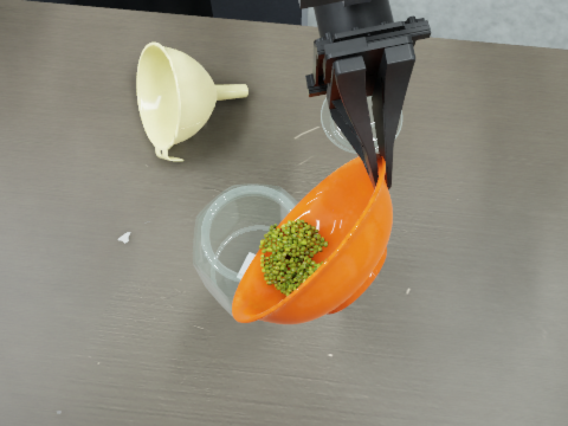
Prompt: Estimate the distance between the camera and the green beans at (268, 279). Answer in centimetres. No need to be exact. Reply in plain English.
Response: It's roughly 62 centimetres from the lens.

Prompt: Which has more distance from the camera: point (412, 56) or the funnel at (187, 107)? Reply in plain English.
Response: The funnel at (187, 107).

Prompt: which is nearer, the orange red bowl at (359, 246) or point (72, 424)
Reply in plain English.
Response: The orange red bowl at (359, 246) is closer to the camera.

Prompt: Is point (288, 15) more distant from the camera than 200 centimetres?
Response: no

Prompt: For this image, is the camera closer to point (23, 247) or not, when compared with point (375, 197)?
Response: no

